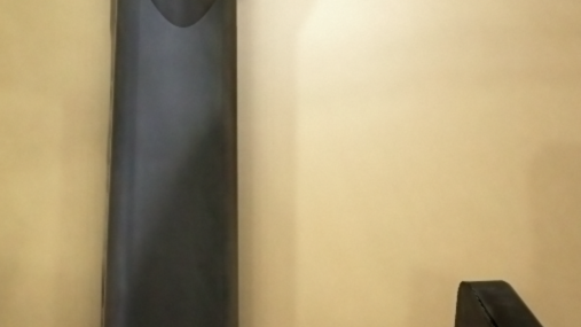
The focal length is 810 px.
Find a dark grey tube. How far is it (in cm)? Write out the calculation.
Location: (166, 127)
Edges: (110, 146), (238, 150)
Size in pixels = √((238 - 110)² + (150 - 146)²) = 128 px
Physical size ≈ 3.2 cm
Depth = focal length · physical size / size in pixels = 810 · 3.2 / 128 = 20.2 cm
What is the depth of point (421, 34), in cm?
23.7
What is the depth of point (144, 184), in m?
0.198
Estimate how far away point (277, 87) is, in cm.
23.2
